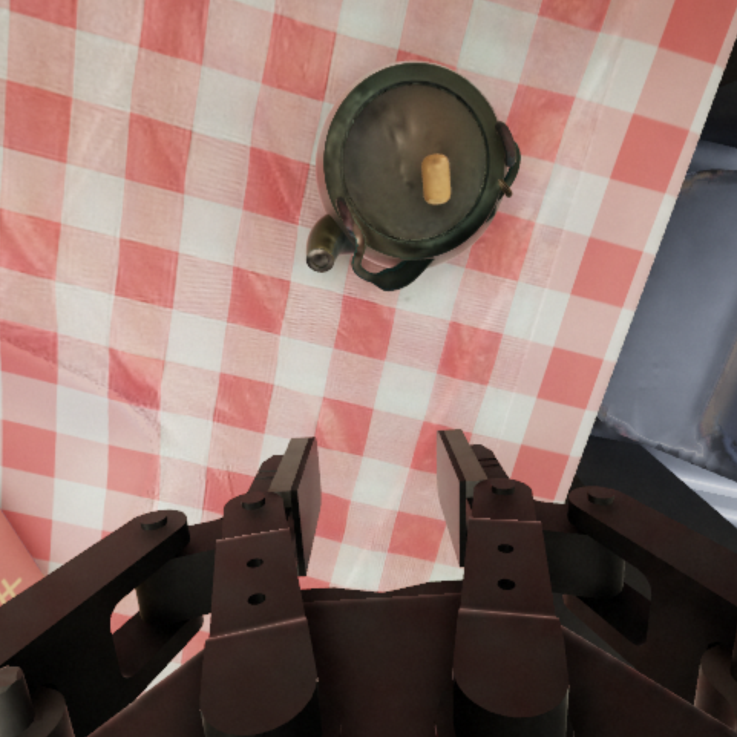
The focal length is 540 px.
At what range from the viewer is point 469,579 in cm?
7.4

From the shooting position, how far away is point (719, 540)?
46.2cm

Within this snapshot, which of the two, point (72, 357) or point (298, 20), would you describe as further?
point (72, 357)

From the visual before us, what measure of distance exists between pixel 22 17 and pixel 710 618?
1.160ft

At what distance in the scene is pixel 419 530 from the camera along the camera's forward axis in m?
0.336

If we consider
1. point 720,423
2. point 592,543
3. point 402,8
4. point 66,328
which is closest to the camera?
point 592,543

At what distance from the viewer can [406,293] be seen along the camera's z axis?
29.9 cm

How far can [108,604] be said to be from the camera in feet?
0.288

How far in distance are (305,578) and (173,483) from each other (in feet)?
0.339

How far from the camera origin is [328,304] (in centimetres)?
30.2

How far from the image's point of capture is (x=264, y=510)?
0.356 ft

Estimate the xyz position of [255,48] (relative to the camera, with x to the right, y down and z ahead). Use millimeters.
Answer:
(-54, -153, 272)

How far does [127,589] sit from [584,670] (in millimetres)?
73

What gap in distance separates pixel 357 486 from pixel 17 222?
0.234 meters

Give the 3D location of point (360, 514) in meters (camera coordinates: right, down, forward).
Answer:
(-0.004, 0.092, 0.334)

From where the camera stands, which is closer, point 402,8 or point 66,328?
point 402,8

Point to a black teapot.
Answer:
(363,241)

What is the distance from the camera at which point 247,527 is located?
102mm
